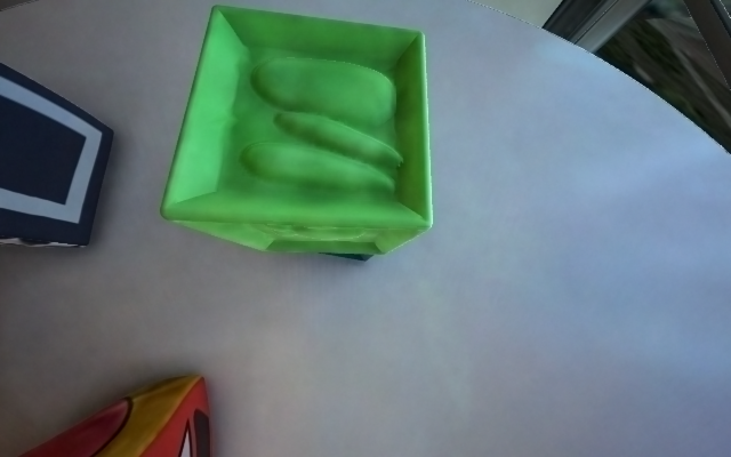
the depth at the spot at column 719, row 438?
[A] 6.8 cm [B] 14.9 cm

[B] 14.9 cm

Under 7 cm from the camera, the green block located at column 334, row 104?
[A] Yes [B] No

[A] Yes

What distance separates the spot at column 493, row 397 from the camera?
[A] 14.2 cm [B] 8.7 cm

[A] 14.2 cm

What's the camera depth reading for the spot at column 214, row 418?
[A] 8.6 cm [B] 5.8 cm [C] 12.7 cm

[C] 12.7 cm

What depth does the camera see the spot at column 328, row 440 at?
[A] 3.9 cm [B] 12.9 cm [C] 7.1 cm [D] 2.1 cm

[B] 12.9 cm

